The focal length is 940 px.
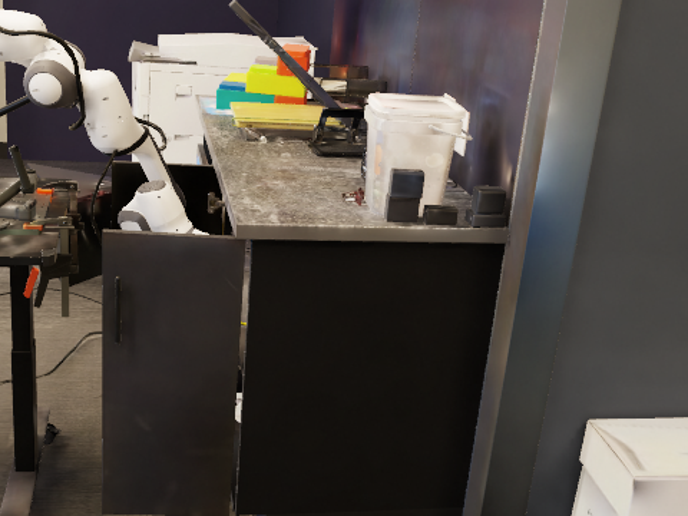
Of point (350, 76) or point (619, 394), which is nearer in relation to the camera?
point (619, 394)

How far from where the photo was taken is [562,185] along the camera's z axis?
2.030m

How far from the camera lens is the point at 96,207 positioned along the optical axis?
3.767m

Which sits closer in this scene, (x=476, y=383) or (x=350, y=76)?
(x=476, y=383)

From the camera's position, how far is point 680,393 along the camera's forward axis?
2.296m

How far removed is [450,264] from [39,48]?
3.351 ft

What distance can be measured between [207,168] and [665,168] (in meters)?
1.179

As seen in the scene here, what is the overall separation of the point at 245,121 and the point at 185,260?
31.58 inches

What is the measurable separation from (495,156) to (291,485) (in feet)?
3.034

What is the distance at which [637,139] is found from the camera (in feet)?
6.670

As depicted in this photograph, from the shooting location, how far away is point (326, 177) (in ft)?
7.941

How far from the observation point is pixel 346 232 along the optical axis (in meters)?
2.060

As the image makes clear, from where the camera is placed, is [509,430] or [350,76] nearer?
[509,430]

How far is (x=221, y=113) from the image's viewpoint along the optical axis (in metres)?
3.032

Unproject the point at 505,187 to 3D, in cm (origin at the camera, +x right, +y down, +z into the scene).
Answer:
(36.9, -16.2, 217.7)

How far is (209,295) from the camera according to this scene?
2.066 m

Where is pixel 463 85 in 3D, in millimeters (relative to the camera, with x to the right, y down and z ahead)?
(308, -446, 2450)
